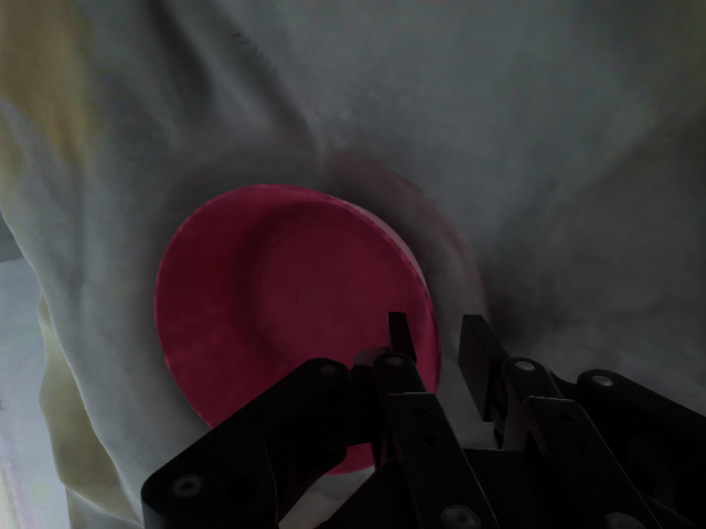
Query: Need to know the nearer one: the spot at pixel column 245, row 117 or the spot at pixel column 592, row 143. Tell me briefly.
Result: That would be the spot at pixel column 592, row 143.
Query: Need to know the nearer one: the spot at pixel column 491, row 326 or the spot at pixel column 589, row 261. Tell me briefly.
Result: Pretty sure it's the spot at pixel column 589, row 261.
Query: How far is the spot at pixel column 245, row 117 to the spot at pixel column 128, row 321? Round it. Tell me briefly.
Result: 0.11 metres
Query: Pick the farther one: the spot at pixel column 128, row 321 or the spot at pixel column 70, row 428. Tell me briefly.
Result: That's the spot at pixel column 70, row 428.
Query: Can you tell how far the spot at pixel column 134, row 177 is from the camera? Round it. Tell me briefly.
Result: Depth: 0.20 metres.
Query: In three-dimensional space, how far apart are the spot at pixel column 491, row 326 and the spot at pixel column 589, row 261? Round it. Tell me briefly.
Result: Around 0.04 metres.
